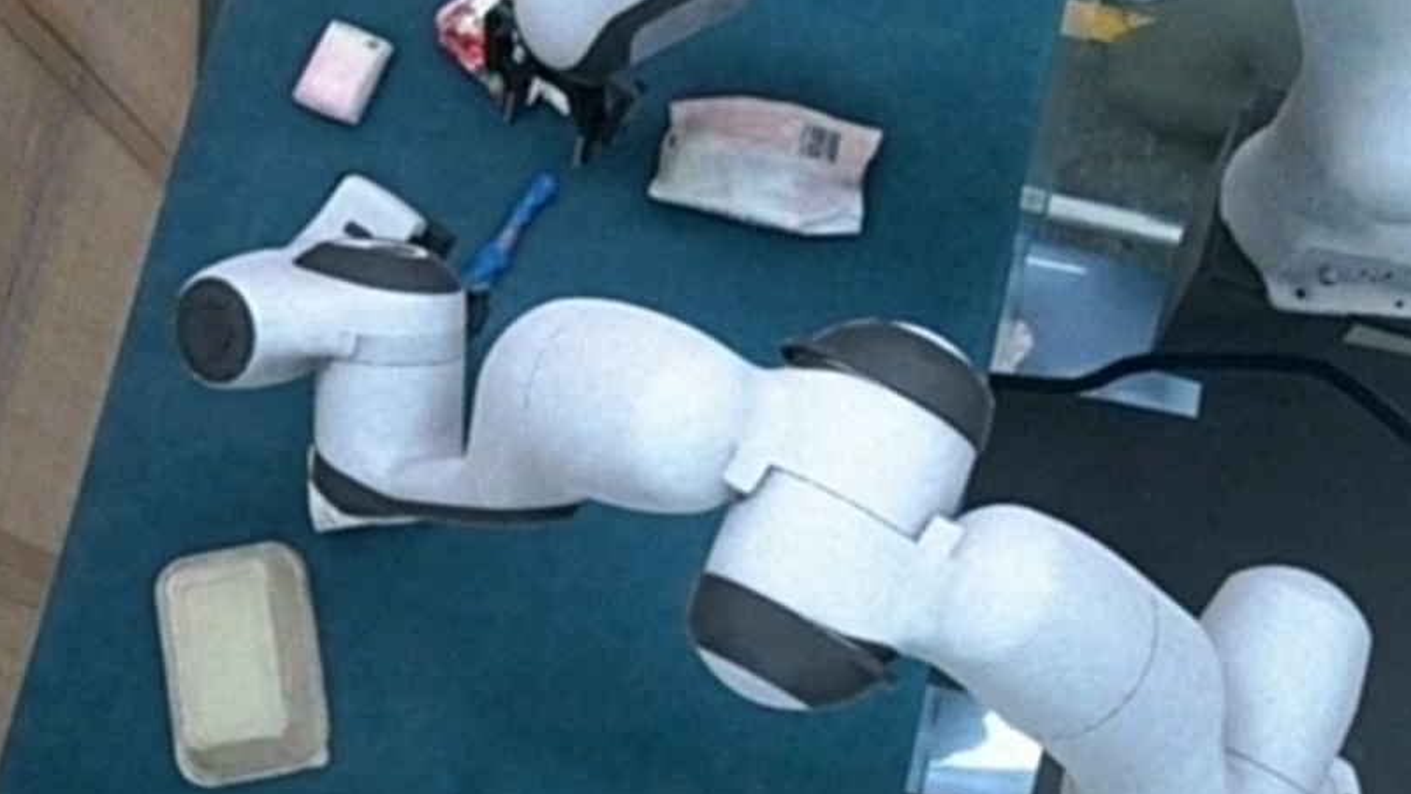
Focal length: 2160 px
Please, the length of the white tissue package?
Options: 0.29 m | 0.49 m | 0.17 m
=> 0.17 m
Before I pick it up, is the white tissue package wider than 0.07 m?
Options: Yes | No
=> Yes
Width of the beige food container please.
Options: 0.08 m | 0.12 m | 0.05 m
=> 0.12 m
